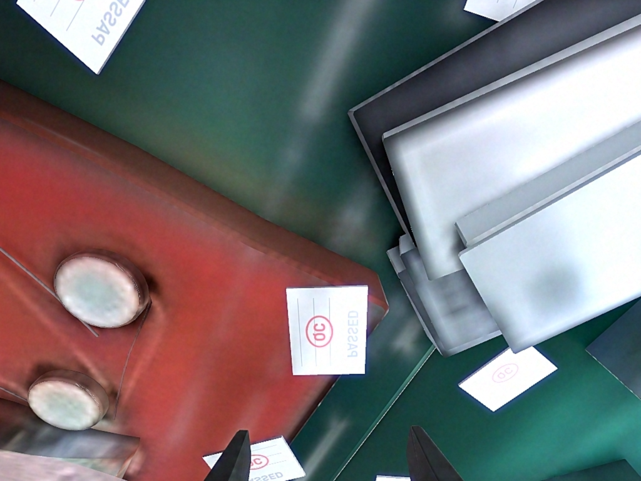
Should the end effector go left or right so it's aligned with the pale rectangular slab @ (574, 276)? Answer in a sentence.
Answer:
Relative to my fingers, the pale rectangular slab @ (574, 276) is on my right.
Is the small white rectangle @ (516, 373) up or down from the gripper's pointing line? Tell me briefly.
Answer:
Go down.
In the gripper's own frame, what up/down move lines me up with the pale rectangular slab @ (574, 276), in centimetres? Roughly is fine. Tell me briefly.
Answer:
The gripper should go 4cm up.
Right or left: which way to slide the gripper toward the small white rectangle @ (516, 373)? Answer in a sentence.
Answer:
To reach the small white rectangle @ (516, 373), the hand has to go right.
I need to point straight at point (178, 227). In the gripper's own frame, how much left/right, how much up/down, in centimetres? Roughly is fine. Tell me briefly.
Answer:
It's 6cm left and 6cm up in the gripper's frame.
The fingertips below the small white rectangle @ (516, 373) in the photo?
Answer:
Yes.
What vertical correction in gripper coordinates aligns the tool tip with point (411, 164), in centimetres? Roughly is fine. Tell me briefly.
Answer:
You'd move 8cm up.
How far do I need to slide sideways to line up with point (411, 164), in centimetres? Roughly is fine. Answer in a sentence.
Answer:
The sideways correction needed to align the end effector with point (411, 164) is 3cm right.
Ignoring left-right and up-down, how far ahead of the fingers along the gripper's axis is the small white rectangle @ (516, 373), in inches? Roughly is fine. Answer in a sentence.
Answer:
The remaining forward travel before the fingers are even with the small white rectangle @ (516, 373) is 3in.
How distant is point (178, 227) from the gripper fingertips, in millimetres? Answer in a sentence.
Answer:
Distance from the claw tips to point (178, 227) is estimated at 91mm.
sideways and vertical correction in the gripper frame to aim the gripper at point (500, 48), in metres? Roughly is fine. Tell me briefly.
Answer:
The gripper should go 0.06m right and 0.12m up.
